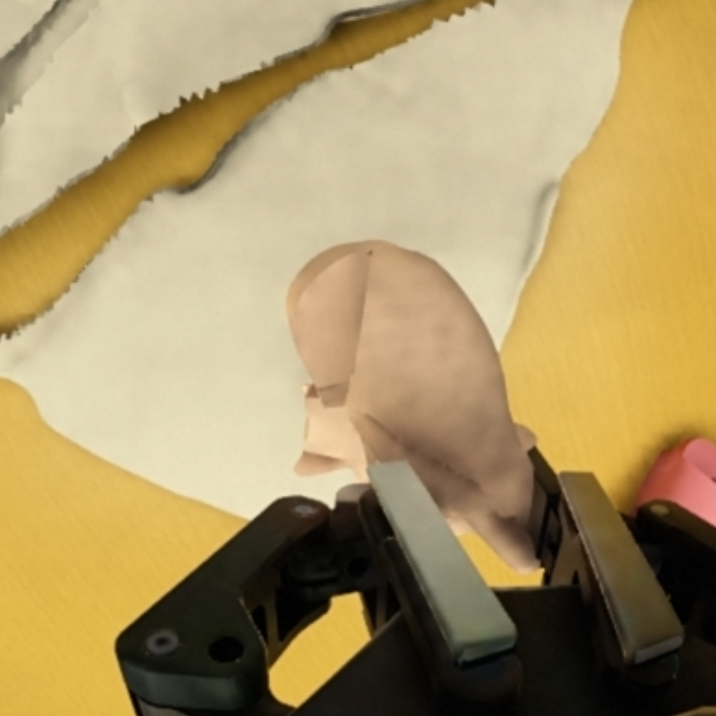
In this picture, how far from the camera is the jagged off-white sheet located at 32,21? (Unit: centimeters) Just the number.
22.7
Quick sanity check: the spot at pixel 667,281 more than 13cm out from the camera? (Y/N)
Y
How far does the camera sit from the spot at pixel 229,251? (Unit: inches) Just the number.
11.1
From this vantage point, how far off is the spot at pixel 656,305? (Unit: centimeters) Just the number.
29.3
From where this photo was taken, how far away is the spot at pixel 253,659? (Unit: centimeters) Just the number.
7.2
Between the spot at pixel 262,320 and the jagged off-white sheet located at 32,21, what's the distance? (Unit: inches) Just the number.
8.4
